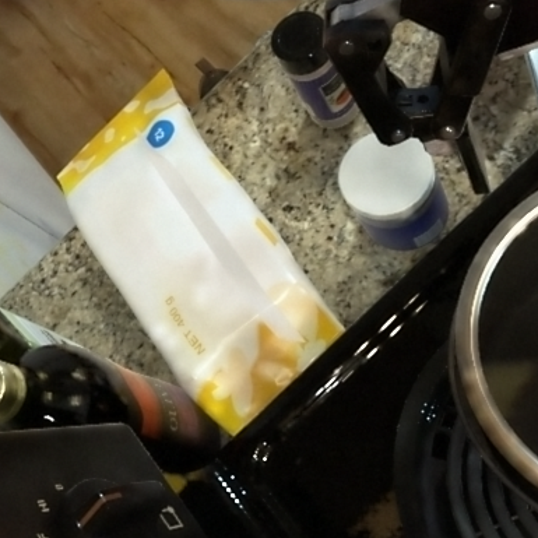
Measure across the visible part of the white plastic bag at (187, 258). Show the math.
Physical span ≈ 12.9 cm
Endpoints: (127, 301), (259, 209)
Span in the image = √((259 - 127)² + (301 - 209)²) = 161 px
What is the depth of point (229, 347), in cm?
61.5
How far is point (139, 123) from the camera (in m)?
0.742
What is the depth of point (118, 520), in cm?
35.0
